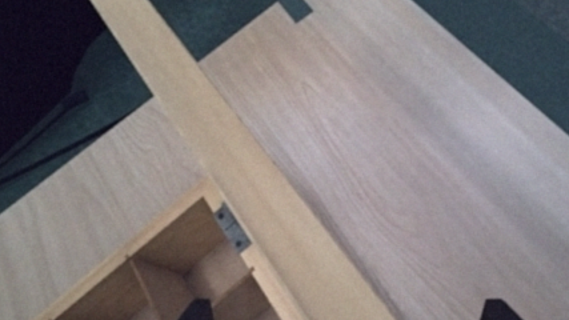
sensor-to-surface at (464,186) distance	37 cm.
straight-line distance the surface at (80,308) to the surface at (331,31)	31 cm.
measured distance the surface at (92,91) to the surface at (357,292)	155 cm.
depth margin the surface at (331,31) over the surface at (140,278)	11 cm.
foreground pick, the surface at (357,292) vs the surface at (339,136)	The surface at (357,292).
which farther the surface at (92,91) vs the surface at (80,308)	The surface at (92,91).
real distance the surface at (140,278) to the surface at (464,186)	24 cm.
